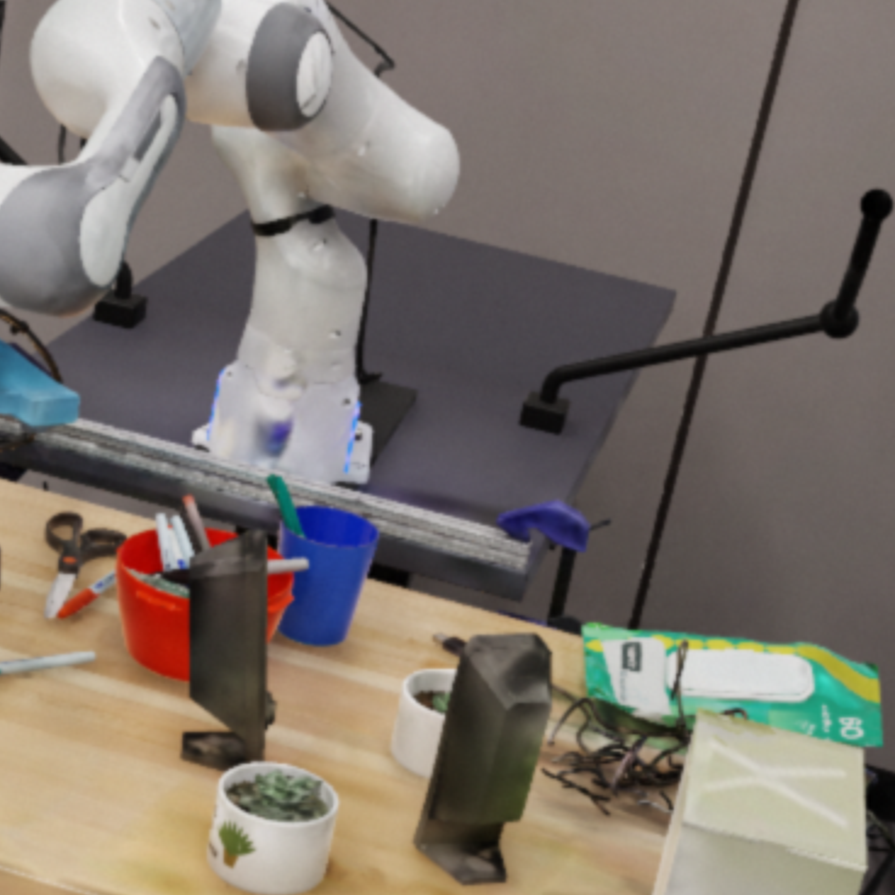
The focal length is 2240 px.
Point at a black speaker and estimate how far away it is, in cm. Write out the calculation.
Location: (494, 755)
Edges: (455, 880), (518, 632)
Span in the image = √((518 − 455)² + (880 − 632)²) = 256 px
Real span ≈ 18.0 cm
Distance = focal length × real span / span in the image = 2240 × 18.0 / 256 = 157.5 cm
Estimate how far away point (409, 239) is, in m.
3.212
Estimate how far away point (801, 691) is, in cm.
182.0
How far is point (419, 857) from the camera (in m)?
1.553
